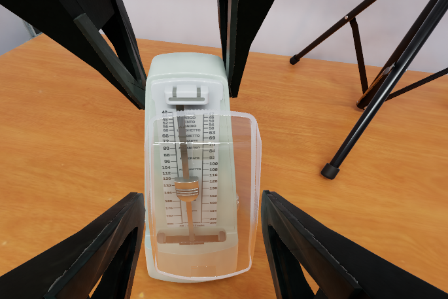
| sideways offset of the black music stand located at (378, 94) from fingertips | Right 22.0 cm. |
